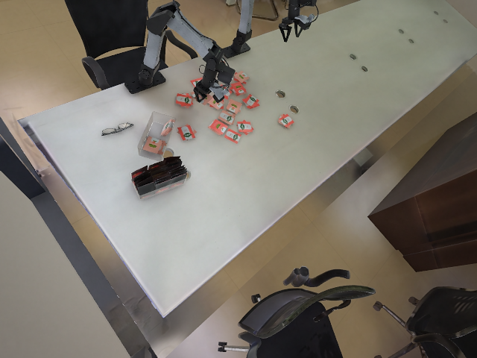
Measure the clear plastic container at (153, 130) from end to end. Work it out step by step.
Physical span ≈ 22.3 cm
Edges: (147, 158), (164, 114)
Span in the image = √((164 − 147)² + (158 − 114)²) = 47 px
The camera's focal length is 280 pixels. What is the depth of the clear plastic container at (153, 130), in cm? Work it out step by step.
Depth = focal length × physical span ÷ span in the image = 280 × 22.3 ÷ 47 = 132.9 cm
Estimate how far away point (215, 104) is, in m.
1.483
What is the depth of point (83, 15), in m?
1.515
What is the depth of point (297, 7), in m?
1.315
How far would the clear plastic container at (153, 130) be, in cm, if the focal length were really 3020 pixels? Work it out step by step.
Depth = focal length × physical span ÷ span in the image = 3020 × 22.3 ÷ 47 = 1432.9 cm
